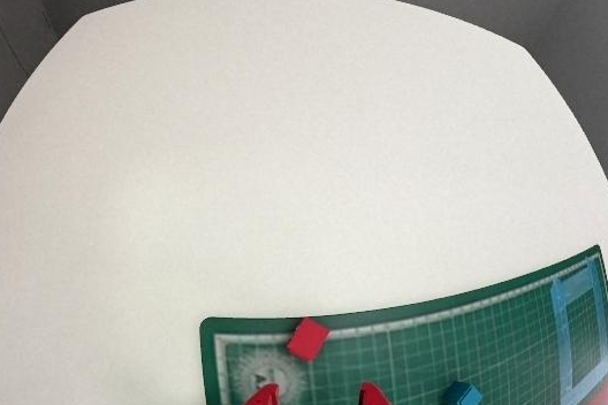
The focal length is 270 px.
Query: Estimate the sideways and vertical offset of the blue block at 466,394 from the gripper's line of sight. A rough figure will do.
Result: Right: 9cm and down: 4cm
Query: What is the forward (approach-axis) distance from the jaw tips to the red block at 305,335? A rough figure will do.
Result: 3cm
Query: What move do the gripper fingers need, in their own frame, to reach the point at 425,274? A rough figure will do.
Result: Right: 8cm, up: 2cm and forward: 8cm
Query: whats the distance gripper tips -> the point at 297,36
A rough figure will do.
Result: 33cm
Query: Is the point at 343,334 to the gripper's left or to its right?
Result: Right
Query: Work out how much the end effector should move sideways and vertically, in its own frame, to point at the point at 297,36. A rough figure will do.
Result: Left: 2cm and up: 26cm
